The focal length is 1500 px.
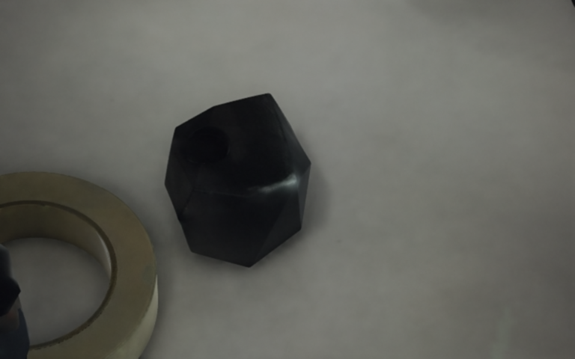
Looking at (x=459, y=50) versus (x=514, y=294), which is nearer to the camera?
(x=514, y=294)

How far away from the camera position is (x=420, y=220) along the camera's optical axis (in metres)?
0.72

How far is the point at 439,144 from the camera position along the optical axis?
750 mm

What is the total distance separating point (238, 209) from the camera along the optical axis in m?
0.67

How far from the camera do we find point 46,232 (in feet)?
2.29

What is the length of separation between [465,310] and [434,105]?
4.98 inches

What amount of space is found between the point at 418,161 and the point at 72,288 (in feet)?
0.60

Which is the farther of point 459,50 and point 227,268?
point 459,50

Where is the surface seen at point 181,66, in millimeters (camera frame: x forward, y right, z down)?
(776, -55, -58)

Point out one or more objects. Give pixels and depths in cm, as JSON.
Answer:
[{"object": "small black block", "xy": [242, 210], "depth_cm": 66.5}]

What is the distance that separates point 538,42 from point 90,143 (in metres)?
0.24

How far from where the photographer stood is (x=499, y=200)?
72.9 centimetres

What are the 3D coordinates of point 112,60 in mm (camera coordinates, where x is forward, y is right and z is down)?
(777, -91, -62)

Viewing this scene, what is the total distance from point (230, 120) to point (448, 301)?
0.427ft

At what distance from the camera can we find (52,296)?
683 millimetres

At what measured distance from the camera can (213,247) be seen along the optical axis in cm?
68.3

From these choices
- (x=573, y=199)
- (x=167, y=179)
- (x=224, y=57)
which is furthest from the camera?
(x=224, y=57)

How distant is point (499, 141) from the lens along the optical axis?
75.2cm
